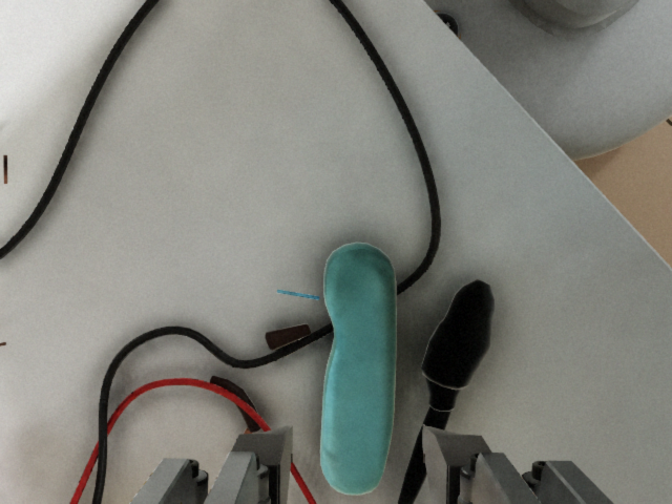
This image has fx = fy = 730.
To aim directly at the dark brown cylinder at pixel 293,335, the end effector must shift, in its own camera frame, up.
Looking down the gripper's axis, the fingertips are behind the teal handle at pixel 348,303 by 30 millimetres.
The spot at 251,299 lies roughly 74 millimetres from the fingertips.
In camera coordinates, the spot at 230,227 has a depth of 272 millimetres.
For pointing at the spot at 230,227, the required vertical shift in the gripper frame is up.
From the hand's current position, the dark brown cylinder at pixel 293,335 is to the left.
